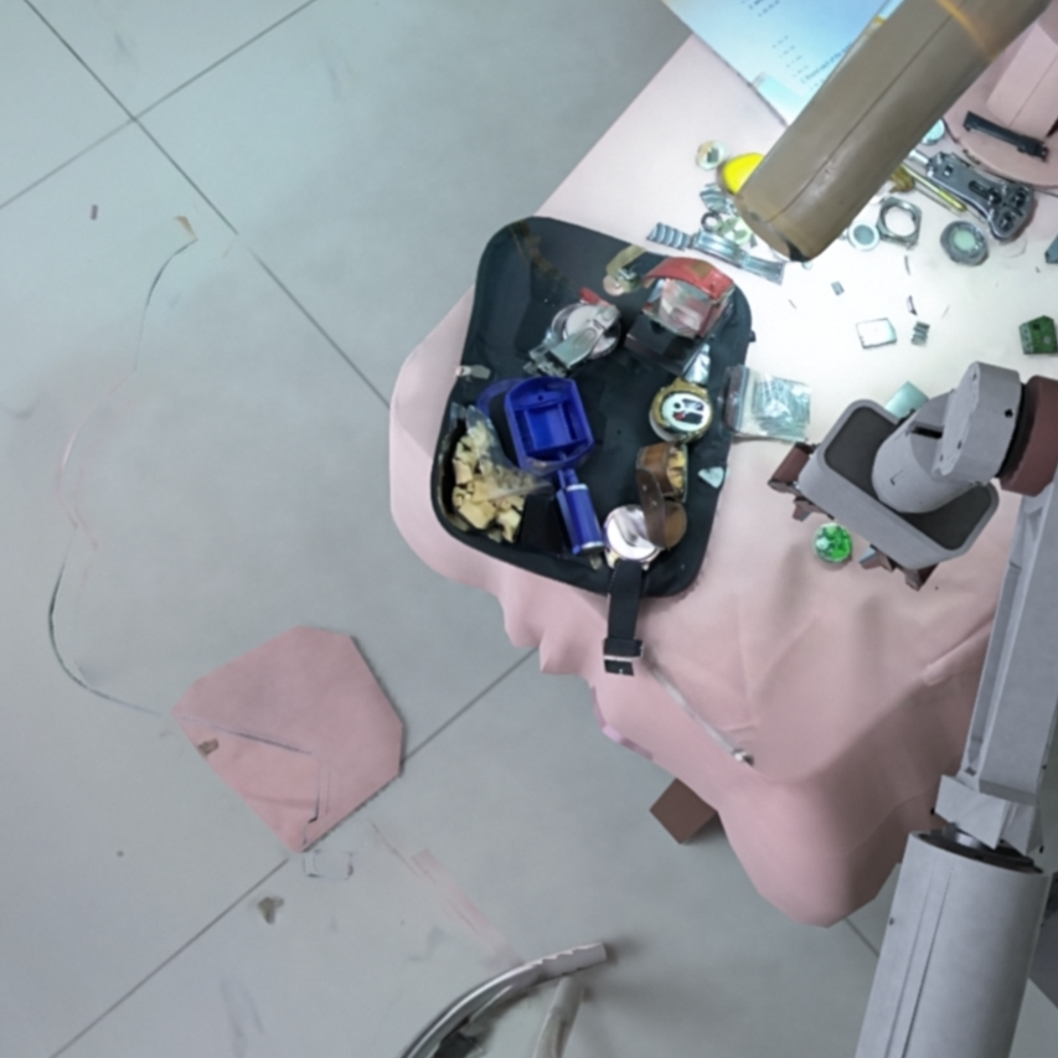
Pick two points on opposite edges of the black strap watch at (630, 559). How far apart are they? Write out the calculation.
Physical span ≈ 9.7 cm
Edges: (630, 505), (630, 658)
Span in the image = 658 - 505 = 153 px
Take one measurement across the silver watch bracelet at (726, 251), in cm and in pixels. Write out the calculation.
Physical span ≈ 6.7 cm
Edges: (694, 238), (783, 275)
Span in the image = √((783 - 694)² + (275 - 238)²) = 96 px
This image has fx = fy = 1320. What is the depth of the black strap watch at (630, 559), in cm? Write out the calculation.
Depth = focal length · physical span / span in the image = 1320 · 9.7 / 153 = 83.7 cm
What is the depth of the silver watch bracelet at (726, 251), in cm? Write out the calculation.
Depth = focal length · physical span / span in the image = 1320 · 6.7 / 96 = 92.1 cm
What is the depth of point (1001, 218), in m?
0.936
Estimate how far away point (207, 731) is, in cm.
110.6
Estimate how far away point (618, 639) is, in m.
0.807
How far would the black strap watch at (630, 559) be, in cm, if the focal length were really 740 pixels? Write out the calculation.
Depth = focal length · physical span / span in the image = 740 · 9.7 / 153 = 46.9 cm
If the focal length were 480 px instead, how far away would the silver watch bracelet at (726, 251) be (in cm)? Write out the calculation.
Depth = focal length · physical span / span in the image = 480 · 6.7 / 96 = 33.5 cm
